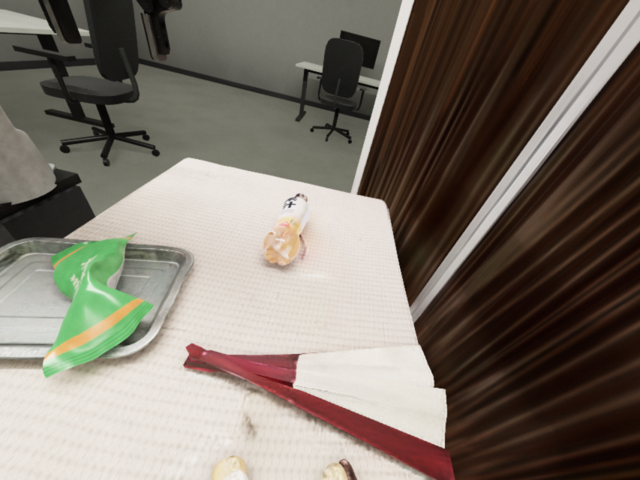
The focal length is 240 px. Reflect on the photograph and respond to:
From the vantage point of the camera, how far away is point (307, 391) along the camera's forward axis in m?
0.280

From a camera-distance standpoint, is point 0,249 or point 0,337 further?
point 0,249

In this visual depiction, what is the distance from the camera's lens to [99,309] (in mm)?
275

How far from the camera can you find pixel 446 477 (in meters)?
0.246

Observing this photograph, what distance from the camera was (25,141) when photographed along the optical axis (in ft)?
1.477

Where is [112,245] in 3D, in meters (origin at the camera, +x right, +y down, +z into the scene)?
(-0.287, 0.007, 0.347)

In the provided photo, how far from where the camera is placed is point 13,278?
1.137ft

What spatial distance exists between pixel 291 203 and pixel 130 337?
0.330m

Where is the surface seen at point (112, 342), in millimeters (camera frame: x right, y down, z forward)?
(-228, 114, 276)

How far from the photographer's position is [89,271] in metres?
0.288

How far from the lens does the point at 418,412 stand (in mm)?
280

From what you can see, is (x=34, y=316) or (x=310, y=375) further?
(x=34, y=316)

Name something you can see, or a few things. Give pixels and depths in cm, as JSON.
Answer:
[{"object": "drink bottle", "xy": [291, 221], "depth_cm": 46.3}]

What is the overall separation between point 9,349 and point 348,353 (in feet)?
1.247

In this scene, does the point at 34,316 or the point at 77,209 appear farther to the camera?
the point at 77,209

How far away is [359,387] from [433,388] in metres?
0.094

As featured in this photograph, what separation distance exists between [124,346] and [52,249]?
0.235 meters

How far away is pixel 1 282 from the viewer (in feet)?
1.117
